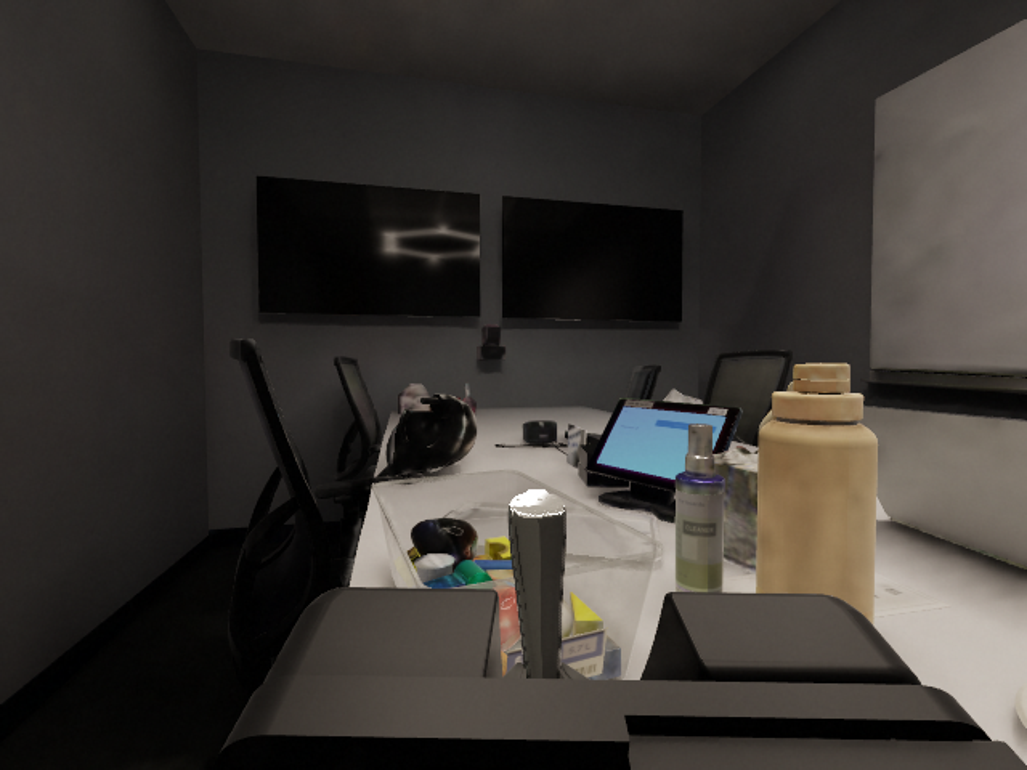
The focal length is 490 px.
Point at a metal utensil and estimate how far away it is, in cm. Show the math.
Location: (525, 518)
Edges: (515, 583), (563, 583)
Size in pixels = 563 - 515 = 48 px
Real size ≈ 1.5 cm
Depth = focal length * real size / size in pixels = 490 * 1.5 / 48 = 15.3 cm
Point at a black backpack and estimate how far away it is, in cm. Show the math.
Location: (442, 435)
Edges: (404, 409), (432, 471)
Size in pixels = sqrt((432 - 404)^2 + (471 - 409)^2) = 68 px
Real size ≈ 15.7 cm
Depth = focal length * real size / size in pixels = 490 * 15.7 / 68 = 113.1 cm
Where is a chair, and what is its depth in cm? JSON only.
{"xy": [283, 576], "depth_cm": 107.7}
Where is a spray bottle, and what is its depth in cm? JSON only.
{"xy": [703, 496], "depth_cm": 50.9}
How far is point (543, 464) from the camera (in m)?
1.297
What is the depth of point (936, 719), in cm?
3.7
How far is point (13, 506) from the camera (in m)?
1.391
